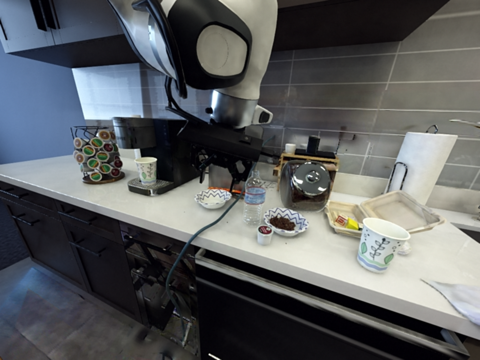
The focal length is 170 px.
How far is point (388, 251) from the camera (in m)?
0.383
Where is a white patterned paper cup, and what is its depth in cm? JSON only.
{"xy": [141, 163], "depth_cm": 71.8}
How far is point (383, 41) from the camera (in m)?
0.663
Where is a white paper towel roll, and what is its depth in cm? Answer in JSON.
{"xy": [431, 160], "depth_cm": 59.3}
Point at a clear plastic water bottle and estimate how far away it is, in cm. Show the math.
Position in the image: (253, 192)
Edges: (252, 226), (256, 170)
Size in the image = sqrt((256 - 252)^2 + (226 - 170)^2) = 56 px
Real size: about 18.8 cm
Depth = focal length * real size / size in the image = 170 * 18.8 / 56 = 57.1 cm
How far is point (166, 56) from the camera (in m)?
0.184
